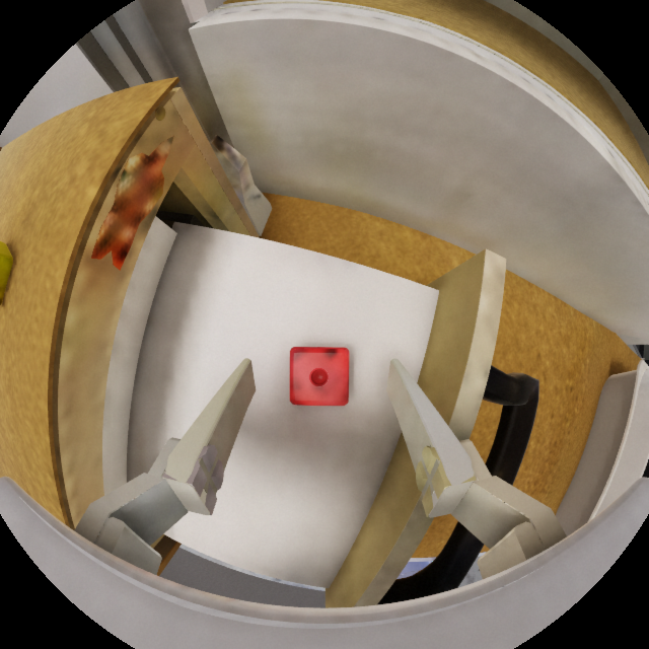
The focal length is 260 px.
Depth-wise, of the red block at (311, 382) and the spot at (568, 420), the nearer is the red block at (311, 382).
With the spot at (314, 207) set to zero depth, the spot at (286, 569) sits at -15.4 cm.
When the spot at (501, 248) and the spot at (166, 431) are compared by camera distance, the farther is the spot at (501, 248).
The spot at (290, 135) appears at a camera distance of 18.8 cm.
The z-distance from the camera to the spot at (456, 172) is 17.7 cm.
